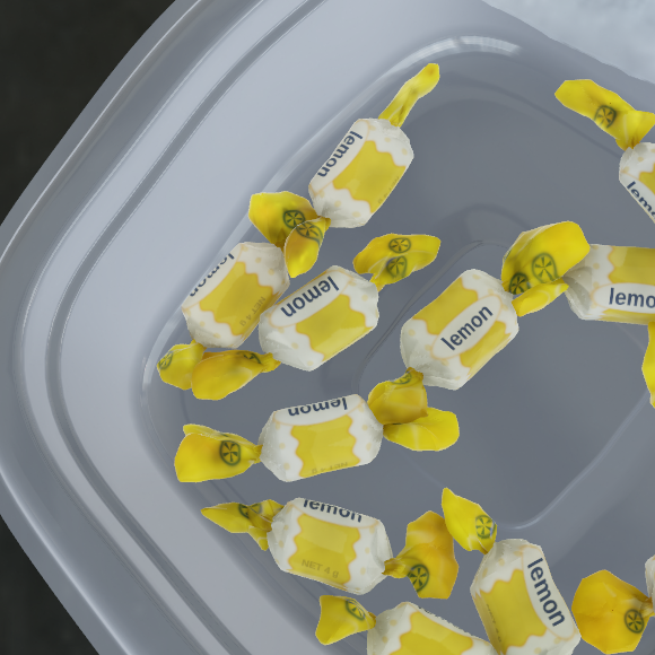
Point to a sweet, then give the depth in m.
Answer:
(440, 356), 0.211 m

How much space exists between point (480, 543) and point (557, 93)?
0.097 m

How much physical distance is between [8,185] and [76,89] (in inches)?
1.08

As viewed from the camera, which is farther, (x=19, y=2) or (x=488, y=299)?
(x=19, y=2)

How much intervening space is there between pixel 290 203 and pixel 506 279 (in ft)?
0.160

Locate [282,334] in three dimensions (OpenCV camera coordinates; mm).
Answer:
(-9, 1, 215)

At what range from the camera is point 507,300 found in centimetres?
21.6

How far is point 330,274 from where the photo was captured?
8.57 inches

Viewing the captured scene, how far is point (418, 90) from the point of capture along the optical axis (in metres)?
0.228

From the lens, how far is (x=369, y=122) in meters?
0.223

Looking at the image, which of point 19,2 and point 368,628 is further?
point 19,2

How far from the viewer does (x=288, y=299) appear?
8.55 inches

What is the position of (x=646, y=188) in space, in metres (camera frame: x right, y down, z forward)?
(0.066, -0.029, 0.217)

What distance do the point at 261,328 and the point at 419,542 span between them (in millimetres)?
54

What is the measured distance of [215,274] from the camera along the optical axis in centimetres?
21.8

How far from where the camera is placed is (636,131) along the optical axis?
0.223 meters

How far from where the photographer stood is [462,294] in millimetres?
215
